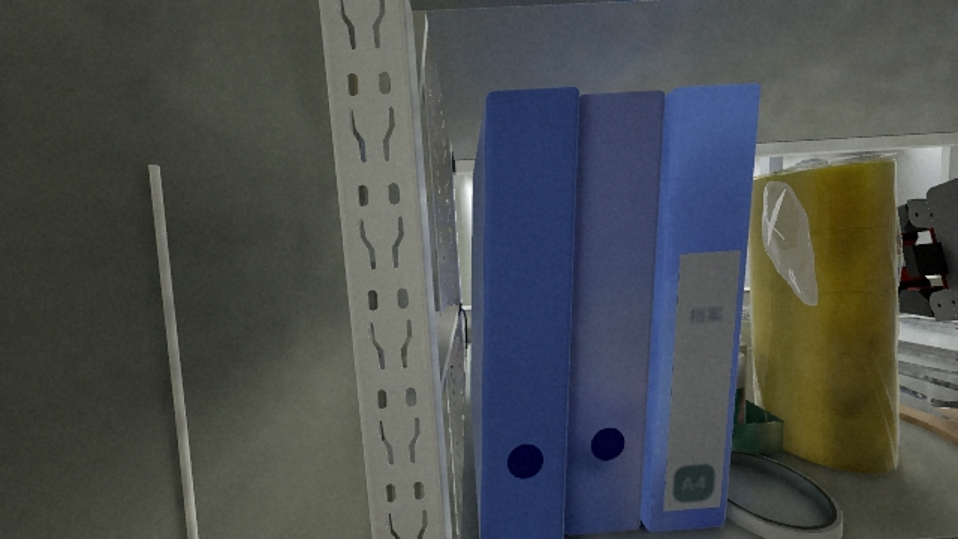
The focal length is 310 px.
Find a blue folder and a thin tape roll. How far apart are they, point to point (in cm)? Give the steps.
Blue folder: pixel (696, 252), depth ≈ 21.5 cm
Thin tape roll: pixel (750, 524), depth ≈ 22.9 cm
Gap in the image plane ≈ 20.4 cm
Depth gap = 22.9 - 21.5 = 1.4 cm
Distance = √(gap in the image plane² + depth gap²) = √(20.4² + 1.4²) = 20.4 cm
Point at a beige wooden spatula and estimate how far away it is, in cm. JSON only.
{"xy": [949, 434], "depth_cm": 30.7}
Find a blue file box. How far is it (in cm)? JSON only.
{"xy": [529, 400], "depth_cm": 21.2}
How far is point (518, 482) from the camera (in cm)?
21.7
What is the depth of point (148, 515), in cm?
23.1
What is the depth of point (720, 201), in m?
0.21
